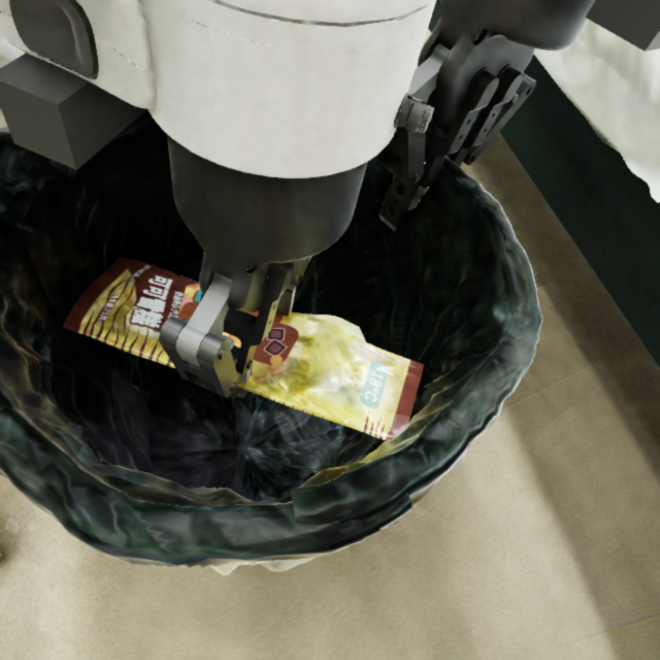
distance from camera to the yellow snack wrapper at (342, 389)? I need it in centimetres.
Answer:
27.8
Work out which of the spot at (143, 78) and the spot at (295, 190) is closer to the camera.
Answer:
spot at (143, 78)
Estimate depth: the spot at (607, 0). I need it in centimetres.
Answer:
18.0
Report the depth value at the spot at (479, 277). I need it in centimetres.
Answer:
27.7
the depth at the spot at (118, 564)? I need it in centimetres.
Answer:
45.6
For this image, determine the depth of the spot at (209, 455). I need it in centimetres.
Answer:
43.7
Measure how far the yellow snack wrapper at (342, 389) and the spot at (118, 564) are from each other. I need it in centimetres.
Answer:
31.7
